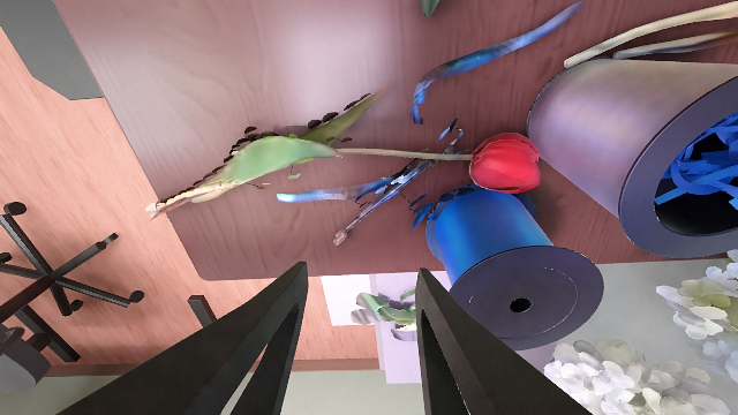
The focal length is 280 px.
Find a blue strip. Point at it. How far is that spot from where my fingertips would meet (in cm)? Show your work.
Where the fingertips would meet: pixel (362, 277), depth ~ 11.0 cm
Blue strip: pixel (326, 195), depth ~ 24.1 cm
Ahead = object depth - fingertip depth = 24.1 - 11.0 = 13.1 cm
Right of the fingertips ~ -3.3 cm
Down from the fingertips ~ -3.7 cm
Total distance = sqrt(ahead**2 + right**2 + down**2) = sqrt(13.1**2 + (-3.3)**2 + (-3.7)**2) = 14.0 cm
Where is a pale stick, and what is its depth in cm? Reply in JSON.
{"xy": [667, 46], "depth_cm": 17.5}
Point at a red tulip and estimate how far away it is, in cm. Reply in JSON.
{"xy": [496, 168], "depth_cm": 19.0}
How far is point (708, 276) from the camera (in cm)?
22.3
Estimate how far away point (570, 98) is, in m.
0.166
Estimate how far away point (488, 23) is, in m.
0.177
